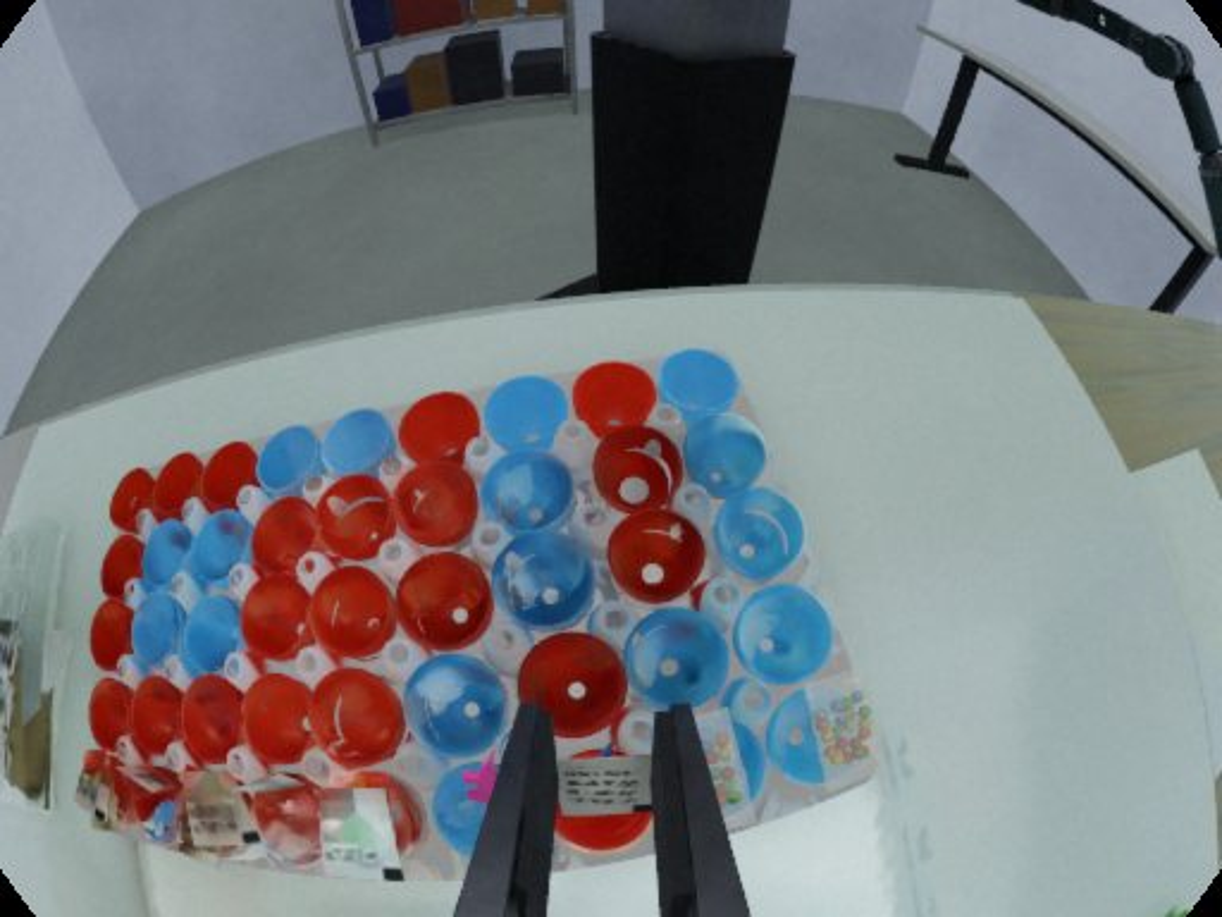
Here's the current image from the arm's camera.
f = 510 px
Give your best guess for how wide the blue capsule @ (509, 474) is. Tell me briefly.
Probably around 3.1cm.
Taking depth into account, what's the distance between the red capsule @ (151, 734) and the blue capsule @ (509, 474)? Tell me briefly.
Just about 17.7cm.
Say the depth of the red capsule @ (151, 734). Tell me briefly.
The red capsule @ (151, 734) sits about 11.3cm away.
